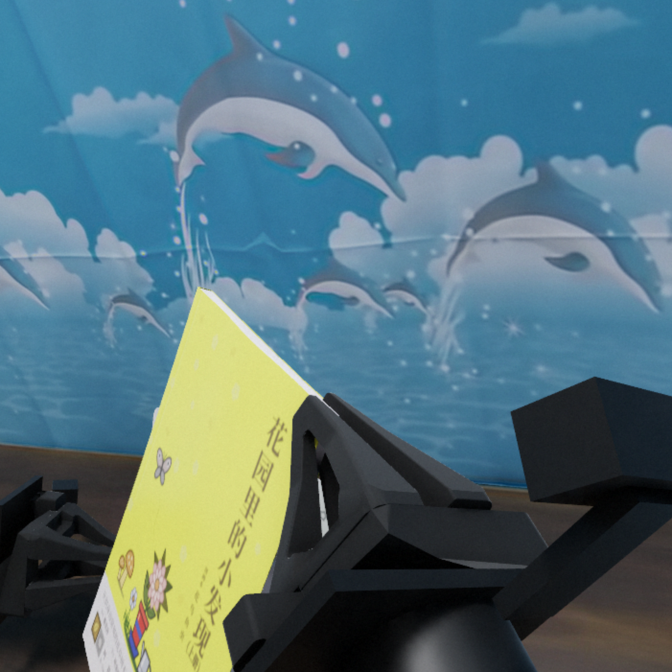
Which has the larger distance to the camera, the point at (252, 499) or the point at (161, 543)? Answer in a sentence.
Depth comparison of the point at (252, 499) and the point at (161, 543): the farther is the point at (161, 543).
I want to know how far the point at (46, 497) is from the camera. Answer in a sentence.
The distance from the camera to the point at (46, 497) is 22.0 in.
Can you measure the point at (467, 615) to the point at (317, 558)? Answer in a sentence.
The Euclidean distance from the point at (467, 615) to the point at (317, 558) measures 1.9 in.
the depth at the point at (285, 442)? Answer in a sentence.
In camera coordinates, the point at (285, 442) has a depth of 11.1 in.
